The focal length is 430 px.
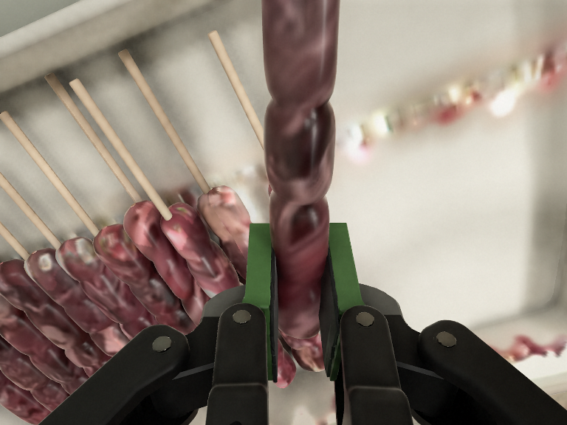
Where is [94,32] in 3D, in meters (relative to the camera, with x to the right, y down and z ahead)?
(-0.067, -0.064, 0.151)

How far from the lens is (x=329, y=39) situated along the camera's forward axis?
9.3cm

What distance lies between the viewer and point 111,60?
7.25 inches

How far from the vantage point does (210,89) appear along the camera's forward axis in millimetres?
192

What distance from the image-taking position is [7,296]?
0.764 ft

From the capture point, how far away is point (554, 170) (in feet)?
0.715

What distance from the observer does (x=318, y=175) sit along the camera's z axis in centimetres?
11.0

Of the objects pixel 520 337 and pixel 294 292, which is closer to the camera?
pixel 294 292

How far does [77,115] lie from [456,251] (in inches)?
8.30

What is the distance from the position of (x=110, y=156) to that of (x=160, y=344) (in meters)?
0.130

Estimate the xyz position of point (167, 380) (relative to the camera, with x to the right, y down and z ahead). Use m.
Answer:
(-0.026, 0.038, 0.096)

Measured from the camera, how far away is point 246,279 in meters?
0.120

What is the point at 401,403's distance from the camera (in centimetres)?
8.3

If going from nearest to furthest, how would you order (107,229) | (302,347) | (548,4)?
(548,4)
(107,229)
(302,347)

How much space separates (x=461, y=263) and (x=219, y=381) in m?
0.199

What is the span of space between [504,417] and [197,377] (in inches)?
2.66

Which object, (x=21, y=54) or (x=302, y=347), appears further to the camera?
(x=302, y=347)
